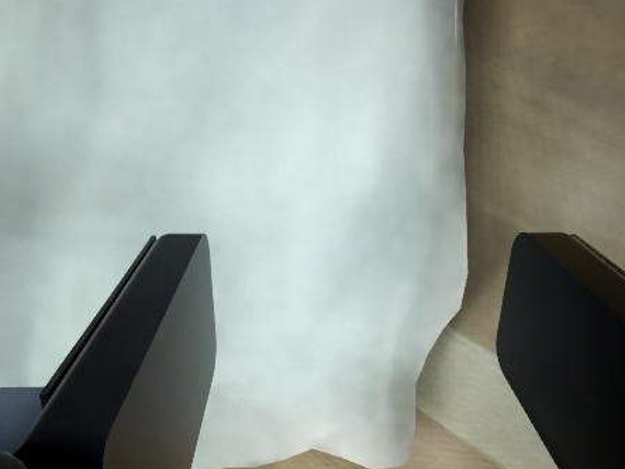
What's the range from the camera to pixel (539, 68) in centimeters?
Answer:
Roughly 8.9 cm.
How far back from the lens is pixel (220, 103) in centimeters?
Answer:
It's roughly 9.3 cm from the lens.
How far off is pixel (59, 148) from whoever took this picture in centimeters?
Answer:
Pixel (59, 148) sits about 9.4 cm away.
